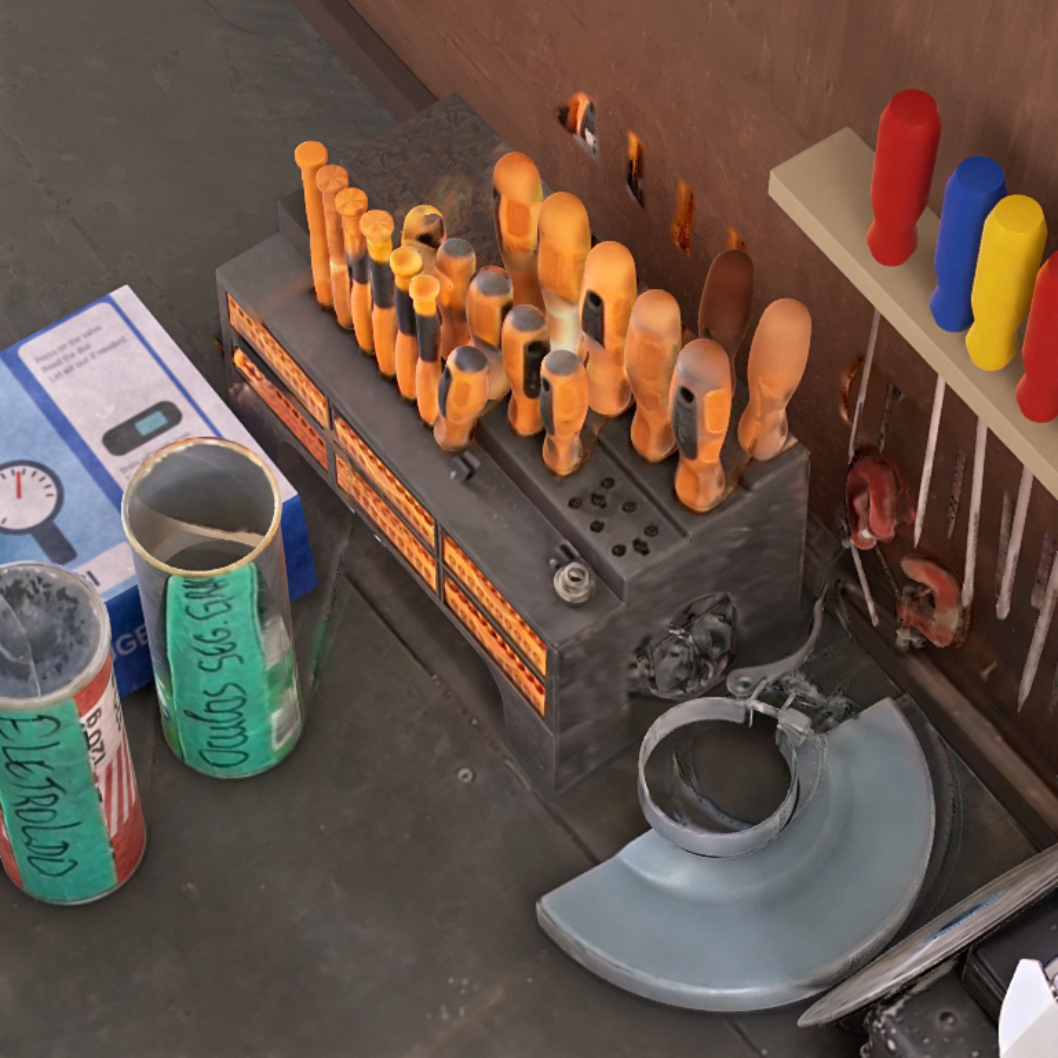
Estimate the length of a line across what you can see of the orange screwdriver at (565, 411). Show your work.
Real span ≈ 2.0 cm
Edge pixels: (540, 411), (586, 411)
Apparent span = 586 - 540 = 46 px
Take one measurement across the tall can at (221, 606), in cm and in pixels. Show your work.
Real span ≈ 6.4 cm
Edge pixels: (143, 615), (289, 599)
Apparent span = √((289 - 143)² + (615 - 599)²) = 147 px
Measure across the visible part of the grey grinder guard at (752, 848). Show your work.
Real span ≈ 18.9 cm
Edge pixels: (596, 974), (909, 722)
Apparent span = √((909 - 596)² + (974 - 722)²) = 402 px
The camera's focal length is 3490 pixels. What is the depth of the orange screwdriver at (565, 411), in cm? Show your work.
Depth = focal length · real span / apparent span = 3490 · 2.0 / 46 = 151.7 cm
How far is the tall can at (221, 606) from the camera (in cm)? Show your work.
Depth = focal length · real span / apparent span = 3490 · 6.4 / 147 = 151.9 cm
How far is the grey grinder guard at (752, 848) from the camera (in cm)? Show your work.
Depth = focal length · real span / apparent span = 3490 · 18.9 / 402 = 164.1 cm
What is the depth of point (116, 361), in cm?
167.8
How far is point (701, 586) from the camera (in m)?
1.549
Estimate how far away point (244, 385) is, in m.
1.665
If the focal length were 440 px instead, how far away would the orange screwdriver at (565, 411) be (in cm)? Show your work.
Depth = focal length · real span / apparent span = 440 · 2.0 / 46 = 19.1 cm
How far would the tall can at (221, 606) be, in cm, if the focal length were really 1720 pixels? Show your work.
Depth = focal length · real span / apparent span = 1720 · 6.4 / 147 = 74.9 cm
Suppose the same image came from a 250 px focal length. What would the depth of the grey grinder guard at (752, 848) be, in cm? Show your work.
Depth = focal length · real span / apparent span = 250 · 18.9 / 402 = 11.8 cm
